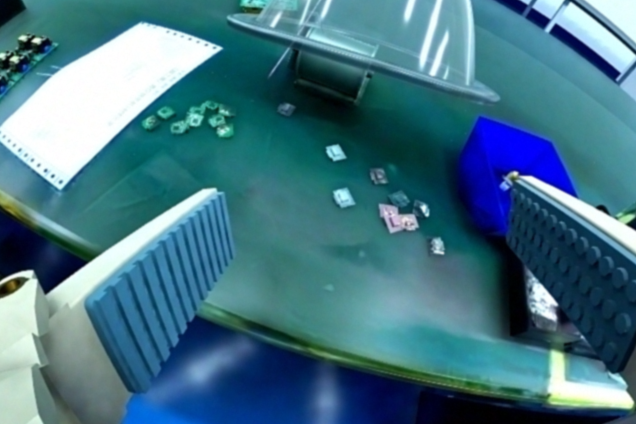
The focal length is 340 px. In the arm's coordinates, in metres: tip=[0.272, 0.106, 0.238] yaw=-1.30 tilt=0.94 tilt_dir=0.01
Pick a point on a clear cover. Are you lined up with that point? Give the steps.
Clear cover: pixel (336, 10)
Where the gripper would land if lowered vertically: (301, 316)
Gap right in the picture ≈ -0.016 m (measured in the arm's xy plane; from this camera angle, the point appears right of the landing spot)
Gap up in the picture ≈ 0.096 m
Picture right, in the arm's axes = (cos(yaw), sin(yaw)) = (cos(-1.30), sin(-1.30)) = (0.267, -0.964)
Picture up, in the arm's axes = (-sin(yaw), cos(yaw)) = (0.964, 0.267)
Move = gap right × picture right + gap up × picture up = -0.016 × (0.267, -0.964) + 0.096 × (0.964, 0.267) = (0.088, 0.041) m
Target = tip + move = (0.272, 0.106) + (0.088, 0.041) = (0.360, 0.147) m
Distance to move = √(0.088² + 0.041²) = 0.097 m
Lined up (within 0.02 m)? 0.097 ≥ 0.02, so no
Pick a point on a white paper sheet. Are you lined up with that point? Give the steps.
White paper sheet: pixel (124, 78)
Where the gripper would land if lowered vertically: (301, 316)
Gap right in the picture ≈ -0.204 m
Gap up in the picture ≈ 0.210 m
Picture right, in the arm's axes = (cos(yaw), sin(yaw)) = (cos(-1.30), sin(-1.30)) = (0.267, -0.964)
Picture up, in the arm's axes = (-sin(yaw), cos(yaw)) = (0.964, 0.267)
Move = gap right × picture right + gap up × picture up = -0.204 × (0.267, -0.964) + 0.210 × (0.964, 0.267) = (0.148, 0.253) m
Target = tip + move = (0.272, 0.106) + (0.148, 0.253) = (0.420, 0.359) m
Distance to move = √(0.148² + 0.253²) = 0.293 m
Lined up (within 0.02 m)? 0.293 ≥ 0.02, so no
